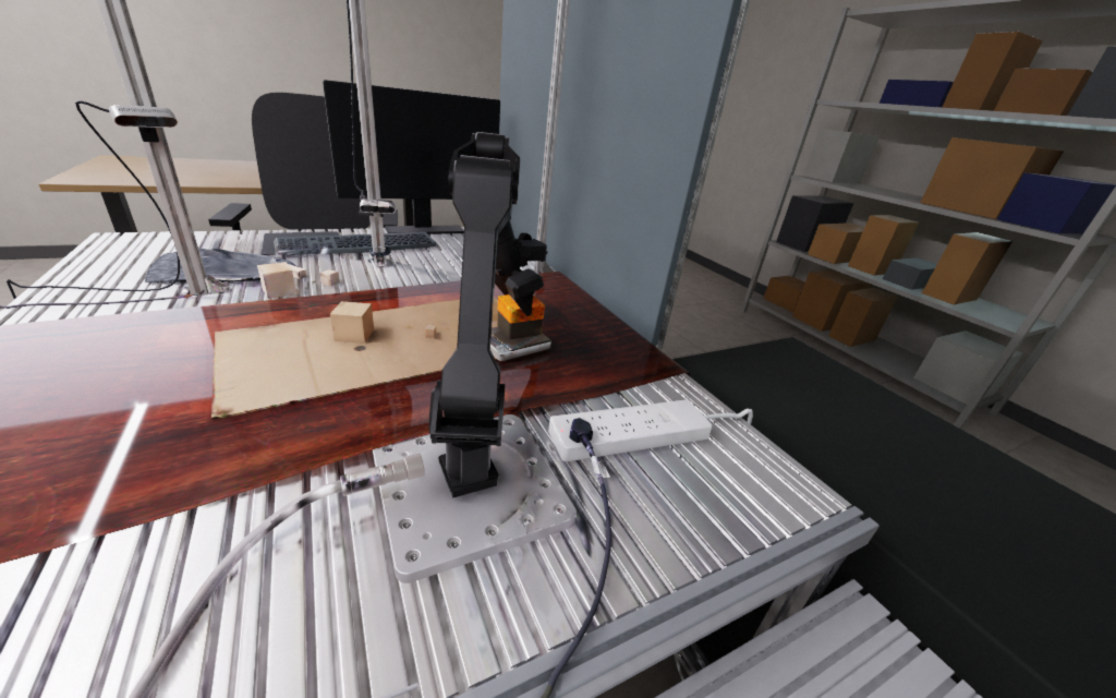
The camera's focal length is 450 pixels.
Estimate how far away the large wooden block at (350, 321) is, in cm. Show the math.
True size ≈ 8.1 cm
Edges: (331, 320), (373, 323)
Size in pixels = √((373 - 331)² + (323 - 320)²) = 42 px
Depth = focal length × true size / size in pixels = 450 × 8.1 / 42 = 86.8 cm
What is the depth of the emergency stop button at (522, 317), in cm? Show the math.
True size ≈ 9.7 cm
Edges: (498, 316), (543, 318)
Size in pixels = √((543 - 498)² + (318 - 316)²) = 45 px
Depth = focal length × true size / size in pixels = 450 × 9.7 / 45 = 97.0 cm
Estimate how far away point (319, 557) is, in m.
0.497
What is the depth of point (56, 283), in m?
0.982
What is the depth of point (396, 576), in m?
0.486
